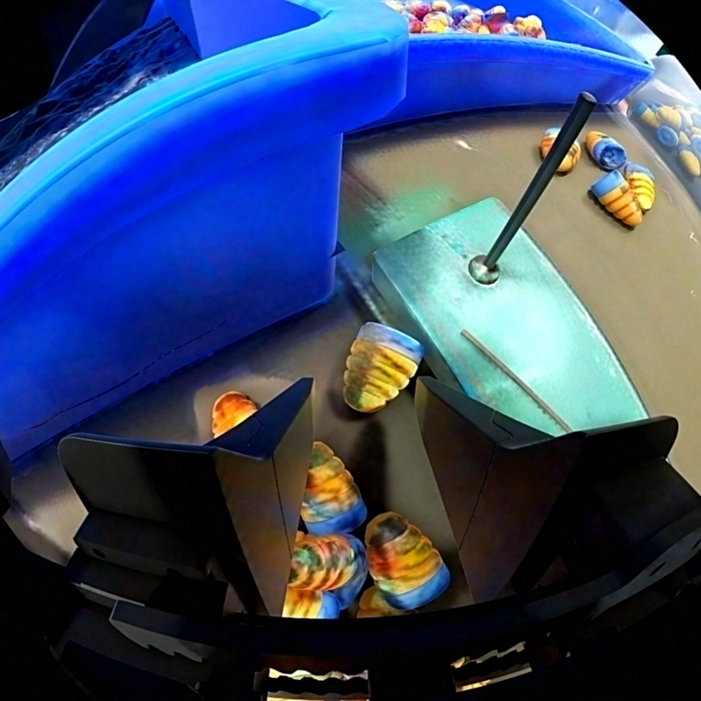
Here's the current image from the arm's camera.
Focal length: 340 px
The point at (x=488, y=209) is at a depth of 140 millimetres.
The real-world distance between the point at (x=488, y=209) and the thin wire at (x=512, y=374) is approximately 79 millimetres.
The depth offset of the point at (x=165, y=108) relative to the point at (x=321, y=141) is -30 millimetres.
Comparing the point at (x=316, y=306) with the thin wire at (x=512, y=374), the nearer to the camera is the thin wire at (x=512, y=374).
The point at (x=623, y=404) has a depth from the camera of 110 millimetres.
